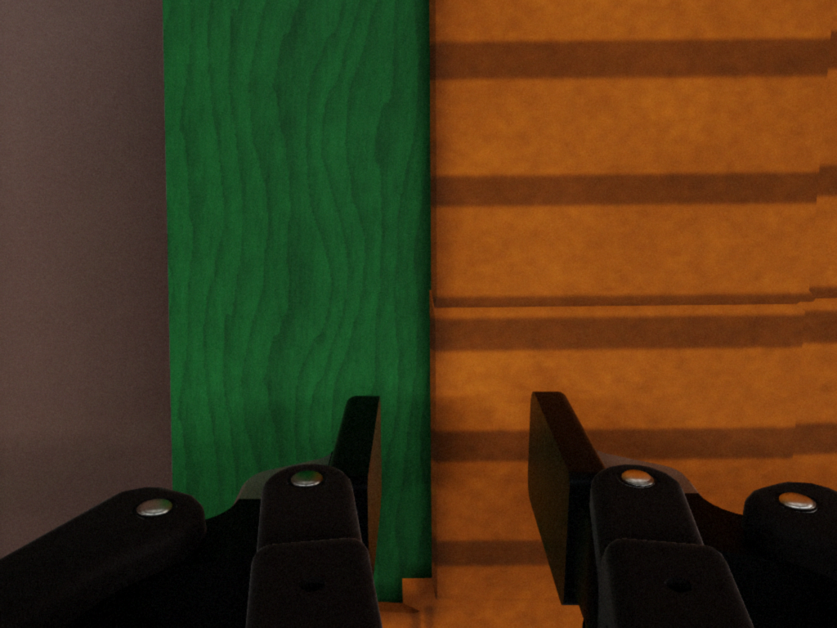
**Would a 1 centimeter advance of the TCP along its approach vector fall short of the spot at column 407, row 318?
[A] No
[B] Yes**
B

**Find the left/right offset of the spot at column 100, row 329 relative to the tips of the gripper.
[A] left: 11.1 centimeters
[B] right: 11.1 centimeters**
A

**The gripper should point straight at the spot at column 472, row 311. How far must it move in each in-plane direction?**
Right: 0.5 centimeters, then up: 2.0 centimeters

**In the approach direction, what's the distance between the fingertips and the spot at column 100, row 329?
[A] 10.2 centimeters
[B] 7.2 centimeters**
A

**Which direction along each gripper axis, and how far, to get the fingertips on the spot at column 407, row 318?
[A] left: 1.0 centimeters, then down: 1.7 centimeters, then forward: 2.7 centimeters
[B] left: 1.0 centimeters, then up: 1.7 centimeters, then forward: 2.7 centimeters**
B

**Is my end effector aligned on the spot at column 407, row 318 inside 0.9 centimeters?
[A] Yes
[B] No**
B

